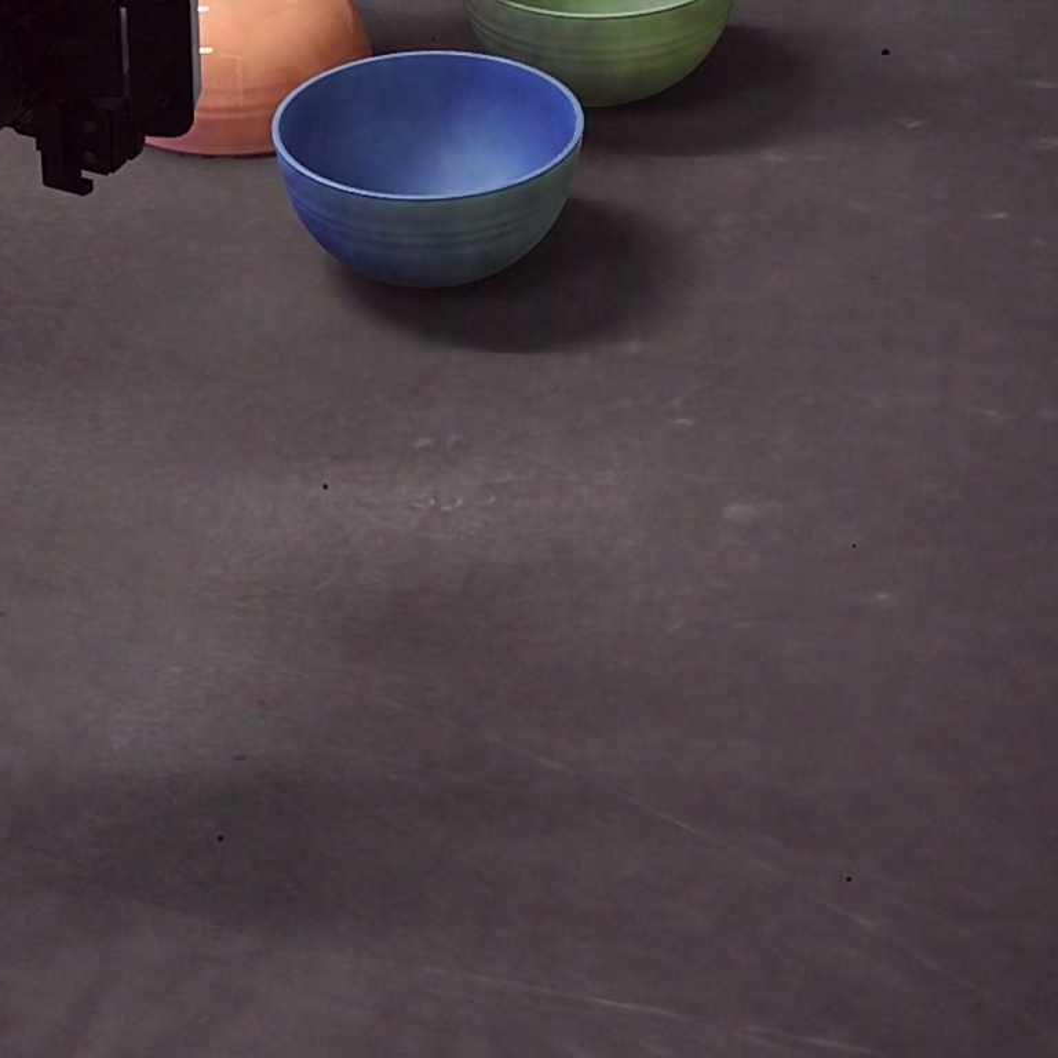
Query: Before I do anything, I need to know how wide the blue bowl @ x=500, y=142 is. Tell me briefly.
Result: 0.14 m, roughly.
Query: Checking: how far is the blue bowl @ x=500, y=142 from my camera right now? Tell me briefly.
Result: 1.79 m from the camera.
